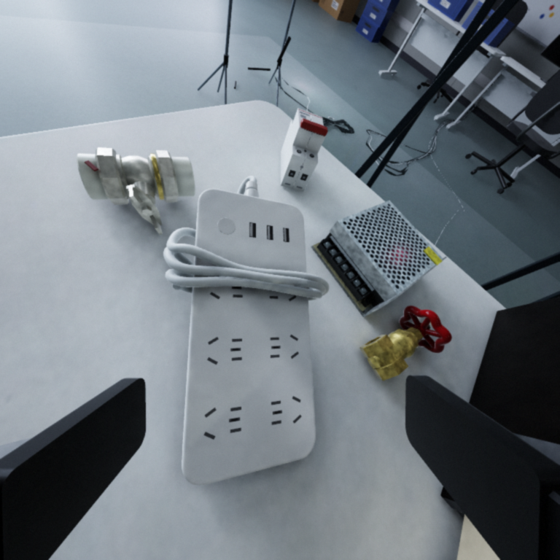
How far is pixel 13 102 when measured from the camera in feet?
3.70

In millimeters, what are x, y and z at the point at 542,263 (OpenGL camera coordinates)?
(1223, 76, -1045)

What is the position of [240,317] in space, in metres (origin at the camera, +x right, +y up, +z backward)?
(-0.027, -0.025, -0.151)

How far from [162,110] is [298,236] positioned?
5.976 feet

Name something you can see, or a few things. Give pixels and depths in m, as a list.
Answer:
- silver metal power supply [366,240]: 0.243 m
- silver metal pipe fitting [176,175]: 0.207 m
- white power strip [262,340]: 0.153 m
- small white block [298,174]: 0.290 m
- brass valve [391,349]: 0.205 m

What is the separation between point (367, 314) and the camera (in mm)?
237

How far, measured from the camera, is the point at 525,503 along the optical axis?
38 millimetres

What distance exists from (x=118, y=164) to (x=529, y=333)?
45.0 cm

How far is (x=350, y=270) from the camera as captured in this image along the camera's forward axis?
9.91 inches

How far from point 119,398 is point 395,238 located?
0.915 ft

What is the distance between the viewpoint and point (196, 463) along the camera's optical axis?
0.406 feet

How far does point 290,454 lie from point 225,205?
0.17 metres

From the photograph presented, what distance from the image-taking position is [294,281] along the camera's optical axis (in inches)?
6.23

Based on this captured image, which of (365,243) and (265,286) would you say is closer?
(265,286)

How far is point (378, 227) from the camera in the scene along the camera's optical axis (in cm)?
26.1

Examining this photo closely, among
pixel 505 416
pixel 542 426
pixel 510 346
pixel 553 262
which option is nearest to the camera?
pixel 542 426

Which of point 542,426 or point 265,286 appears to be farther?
point 542,426

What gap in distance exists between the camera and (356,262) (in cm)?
24.5
